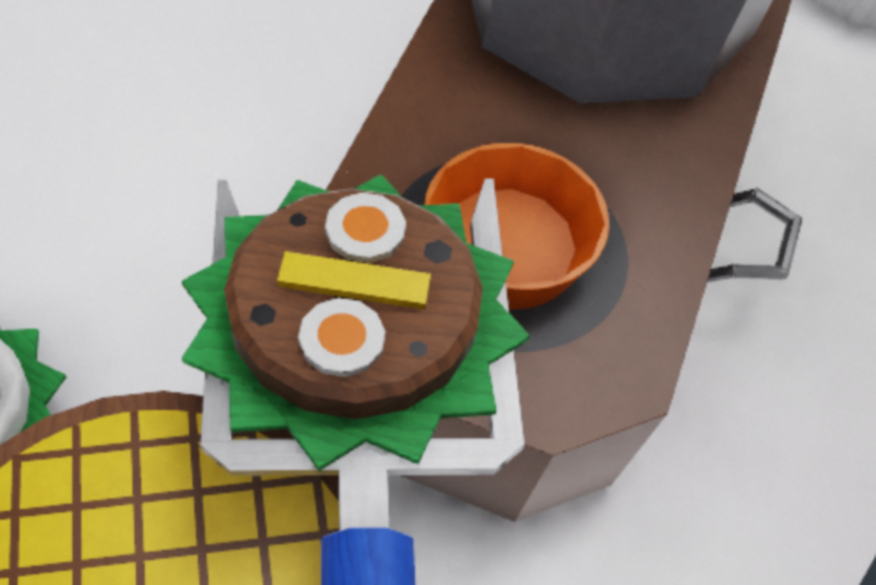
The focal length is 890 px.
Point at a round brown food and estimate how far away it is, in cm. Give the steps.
Position in the image: (370, 347)
Edges: (198, 333), (510, 313)
Apparent size = sqrt((510 - 198)^2 + (333 - 313)^2) = 313 px
Real size: about 9.6 cm
Depth = focal length * real size / apparent size = 890 * 9.6 / 313 = 27.3 cm
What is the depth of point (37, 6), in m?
0.532
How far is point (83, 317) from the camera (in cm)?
43.4
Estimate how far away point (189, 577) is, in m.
0.284
